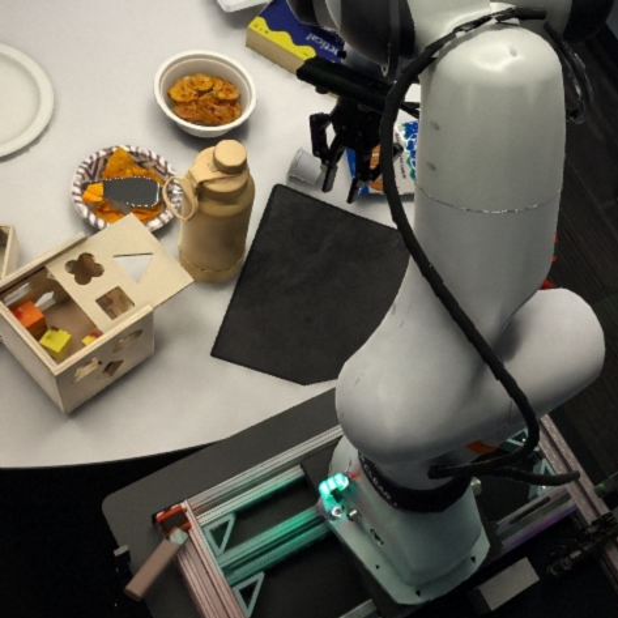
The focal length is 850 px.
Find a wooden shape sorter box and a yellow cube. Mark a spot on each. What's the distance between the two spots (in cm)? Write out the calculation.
Wooden shape sorter box: at (88, 305), depth ≈ 104.2 cm
Yellow cube: at (59, 337), depth ≈ 110.1 cm
Gap across the image ≈ 7.3 cm
Depth gap = 110.1 − 104.2 = 5.9 cm
Straight-line distance = √(gap across the image² + depth gap²) = √(7.3² + 5.9²) = 9.4 cm
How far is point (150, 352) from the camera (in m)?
1.161
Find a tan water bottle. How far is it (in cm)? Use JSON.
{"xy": [203, 246], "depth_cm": 114.2}
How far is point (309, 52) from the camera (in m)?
1.413
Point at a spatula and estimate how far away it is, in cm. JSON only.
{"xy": [135, 196], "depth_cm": 123.4}
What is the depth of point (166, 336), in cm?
118.9
